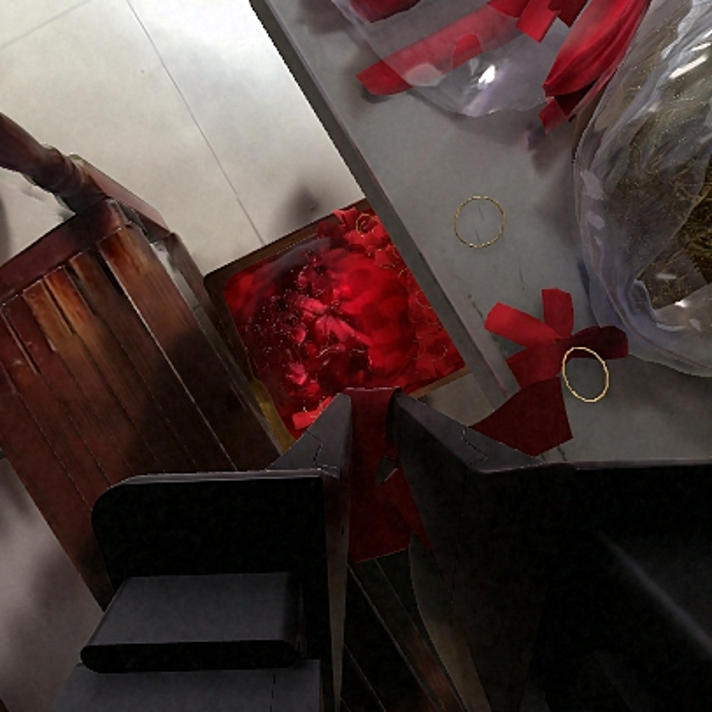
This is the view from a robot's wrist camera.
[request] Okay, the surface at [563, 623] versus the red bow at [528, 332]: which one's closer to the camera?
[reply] surface at [563, 623]
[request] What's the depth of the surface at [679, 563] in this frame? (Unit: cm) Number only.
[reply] 3.8
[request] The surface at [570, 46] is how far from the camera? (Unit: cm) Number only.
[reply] 14.4
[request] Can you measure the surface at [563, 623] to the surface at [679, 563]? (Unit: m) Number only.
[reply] 0.019
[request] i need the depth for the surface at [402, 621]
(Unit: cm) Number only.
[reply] 63.4
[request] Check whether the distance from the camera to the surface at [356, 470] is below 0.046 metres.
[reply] no
